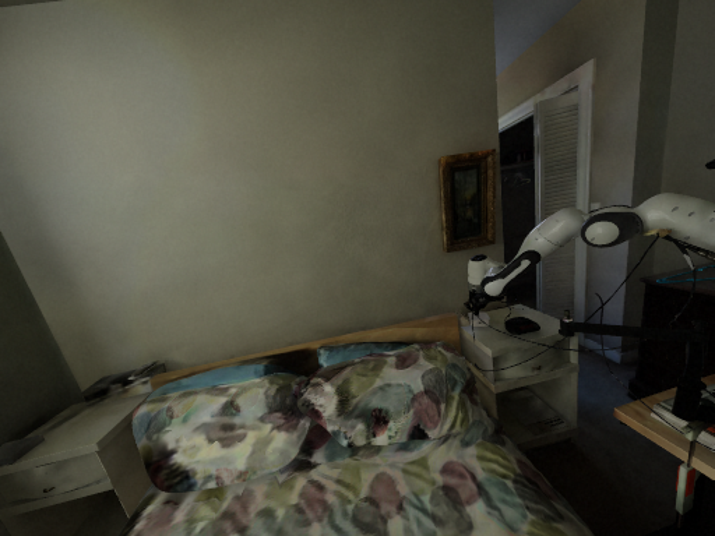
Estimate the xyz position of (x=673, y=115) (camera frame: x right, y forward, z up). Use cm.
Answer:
(187.2, 133.8, 90.5)

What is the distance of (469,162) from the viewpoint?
1.23 meters

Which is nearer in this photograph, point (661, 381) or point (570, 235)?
point (570, 235)

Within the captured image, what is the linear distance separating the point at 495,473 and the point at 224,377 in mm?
1234

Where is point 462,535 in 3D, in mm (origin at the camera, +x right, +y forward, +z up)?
(312, 669, -791)

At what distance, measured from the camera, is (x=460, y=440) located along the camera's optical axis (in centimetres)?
90.2

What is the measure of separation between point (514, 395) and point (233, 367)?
1.70 meters

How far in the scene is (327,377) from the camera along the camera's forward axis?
1.05 meters

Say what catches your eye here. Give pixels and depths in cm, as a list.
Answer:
- nightstand [60,478]: 92.6 cm
- dotted bedding [435,376]: 99.7 cm

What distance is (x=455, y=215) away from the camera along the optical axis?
1.30 metres

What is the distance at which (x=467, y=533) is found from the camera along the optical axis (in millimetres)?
669

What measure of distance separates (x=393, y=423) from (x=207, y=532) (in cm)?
70.5

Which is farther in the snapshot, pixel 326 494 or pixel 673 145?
pixel 673 145

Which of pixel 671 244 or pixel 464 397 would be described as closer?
pixel 464 397

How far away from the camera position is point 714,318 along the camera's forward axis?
3.396 feet

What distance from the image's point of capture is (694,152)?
1.29m

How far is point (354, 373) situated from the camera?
3.393 feet

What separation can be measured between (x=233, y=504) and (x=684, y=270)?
2.44 metres
